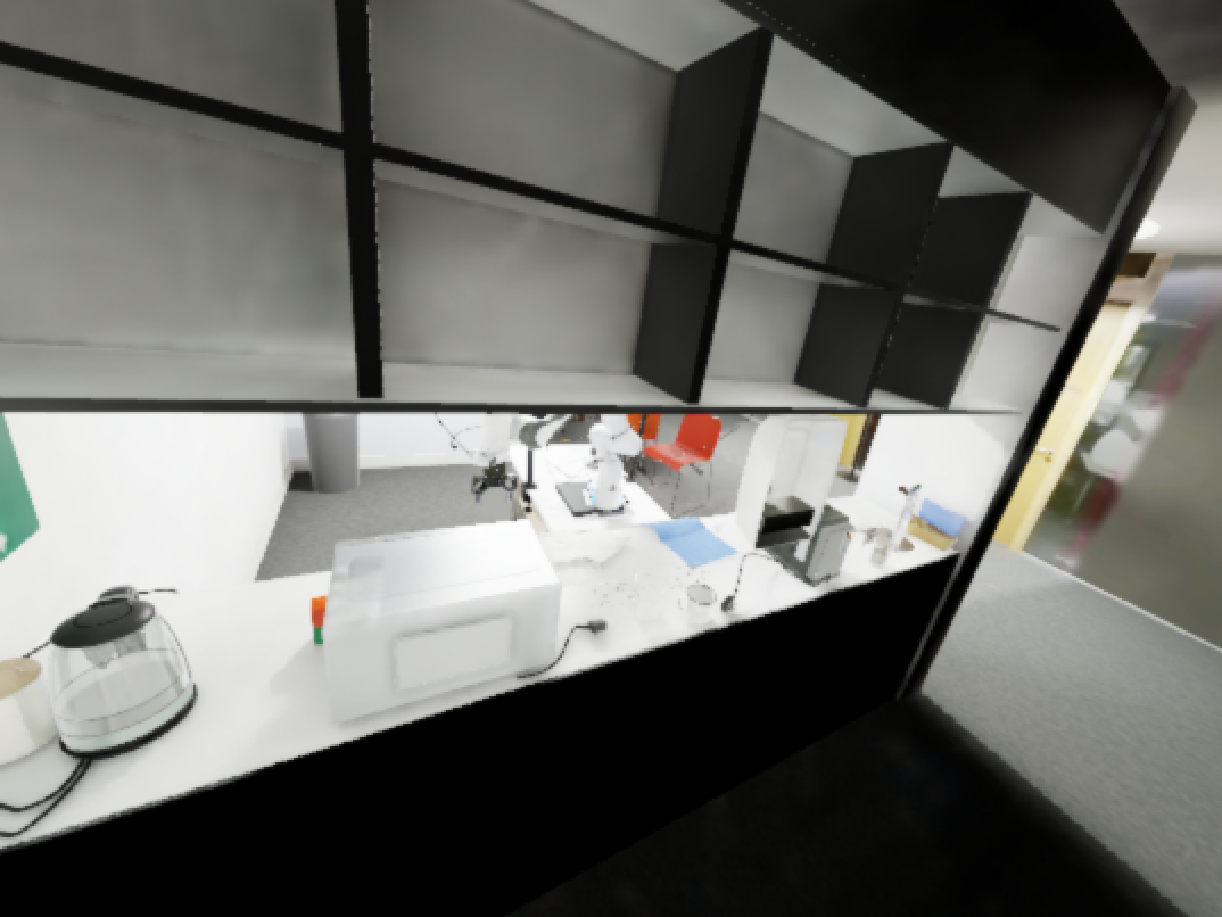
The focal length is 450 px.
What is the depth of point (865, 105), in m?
0.963
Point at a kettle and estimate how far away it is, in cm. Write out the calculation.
Pixel: (117, 658)
Endpoints: (77, 614), (145, 733)
Size in pixels = √((145 - 77)² + (733 - 614)²) = 137 px
Real size ≈ 23.8 cm
Distance = focal length · real size / size in pixels = 450 · 23.8 / 137 = 78.2 cm
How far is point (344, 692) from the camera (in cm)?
85.6
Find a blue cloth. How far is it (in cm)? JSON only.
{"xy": [688, 538], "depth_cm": 177.7}
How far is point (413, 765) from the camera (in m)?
0.951
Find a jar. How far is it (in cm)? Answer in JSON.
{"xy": [1, 738], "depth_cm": 72.5}
